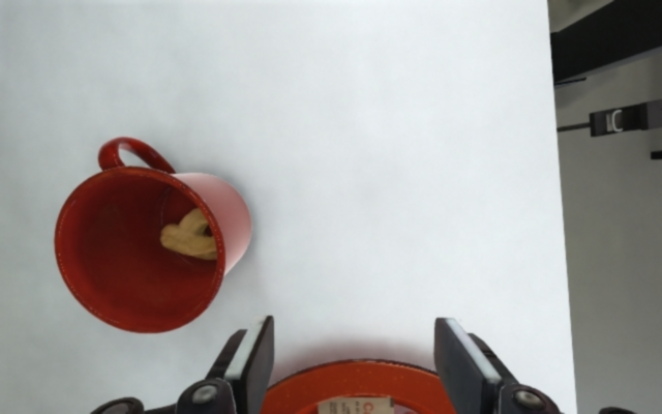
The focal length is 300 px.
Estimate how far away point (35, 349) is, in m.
0.256
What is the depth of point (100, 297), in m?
0.167
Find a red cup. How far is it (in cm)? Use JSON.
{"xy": [122, 296], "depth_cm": 17.6}
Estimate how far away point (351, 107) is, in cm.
21.7
